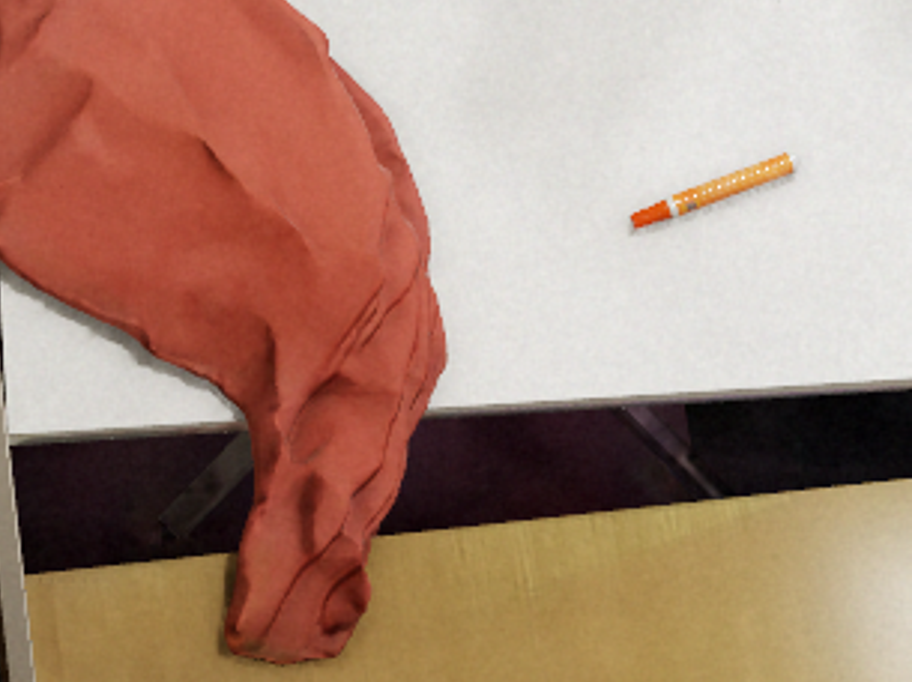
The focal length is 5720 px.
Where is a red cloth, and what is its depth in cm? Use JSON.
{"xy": [276, 166], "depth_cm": 410.1}
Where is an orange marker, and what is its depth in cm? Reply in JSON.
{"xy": [677, 201], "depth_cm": 414.0}
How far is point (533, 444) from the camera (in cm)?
485.4
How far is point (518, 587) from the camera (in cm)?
405.1
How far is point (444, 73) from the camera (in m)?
4.203
